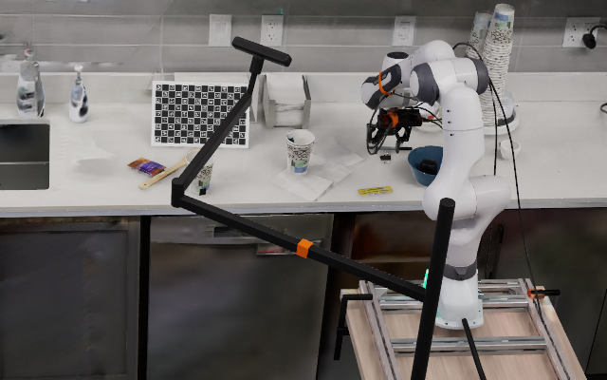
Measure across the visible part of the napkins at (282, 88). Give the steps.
Physical size ~ 12.2 cm
Edges: (269, 88), (306, 88)
Size in the image = 306 - 269 = 37 px
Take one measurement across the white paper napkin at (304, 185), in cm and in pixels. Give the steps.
Physical size ~ 16.1 cm
Edges: (275, 176), (323, 191)
Size in the image = sqrt((323 - 275)**2 + (191 - 176)**2) = 50 px
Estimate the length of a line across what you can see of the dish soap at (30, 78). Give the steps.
Physical size ~ 25.4 cm
Edges: (30, 41), (30, 118)
Size in the image = 118 - 41 = 77 px
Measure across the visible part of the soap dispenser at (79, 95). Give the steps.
Physical size ~ 19.3 cm
Edges: (79, 65), (79, 123)
Size in the image = 123 - 65 = 58 px
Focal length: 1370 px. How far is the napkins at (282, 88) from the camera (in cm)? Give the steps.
Distance from the camera = focal length * physical size / size in the image = 1370 * 12.2 / 37 = 451.7 cm
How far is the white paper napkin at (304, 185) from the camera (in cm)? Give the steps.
Distance from the camera = focal length * physical size / size in the image = 1370 * 16.1 / 50 = 441.1 cm
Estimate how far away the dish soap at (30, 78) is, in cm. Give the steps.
Distance from the camera = focal length * physical size / size in the image = 1370 * 25.4 / 77 = 451.9 cm
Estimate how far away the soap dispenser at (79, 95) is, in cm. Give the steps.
Distance from the camera = focal length * physical size / size in the image = 1370 * 19.3 / 58 = 455.9 cm
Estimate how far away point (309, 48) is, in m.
4.529
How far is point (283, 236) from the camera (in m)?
3.176
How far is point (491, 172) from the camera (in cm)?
434.6
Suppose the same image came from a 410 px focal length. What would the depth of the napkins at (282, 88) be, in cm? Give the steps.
Distance from the camera = focal length * physical size / size in the image = 410 * 12.2 / 37 = 135.2 cm
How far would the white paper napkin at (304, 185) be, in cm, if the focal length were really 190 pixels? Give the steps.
Distance from the camera = focal length * physical size / size in the image = 190 * 16.1 / 50 = 61.2 cm
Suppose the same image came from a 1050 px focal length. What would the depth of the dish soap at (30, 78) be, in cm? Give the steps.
Distance from the camera = focal length * physical size / size in the image = 1050 * 25.4 / 77 = 346.4 cm
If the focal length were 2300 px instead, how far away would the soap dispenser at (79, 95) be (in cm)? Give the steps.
Distance from the camera = focal length * physical size / size in the image = 2300 * 19.3 / 58 = 765.3 cm
